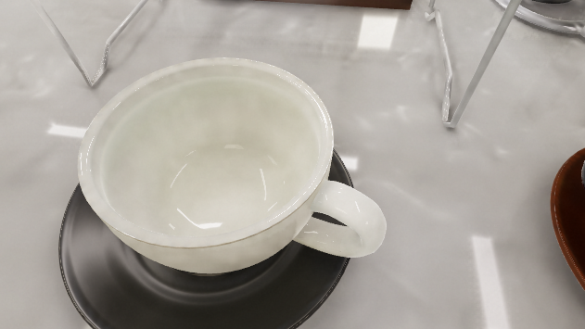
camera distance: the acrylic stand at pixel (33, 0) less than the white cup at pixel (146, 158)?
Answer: No
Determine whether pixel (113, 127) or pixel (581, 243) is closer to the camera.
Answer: Pixel (113, 127)
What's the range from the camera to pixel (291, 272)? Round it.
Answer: About 0.16 meters
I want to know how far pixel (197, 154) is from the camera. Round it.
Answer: About 0.20 meters
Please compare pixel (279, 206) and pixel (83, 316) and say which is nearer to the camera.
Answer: Pixel (83, 316)
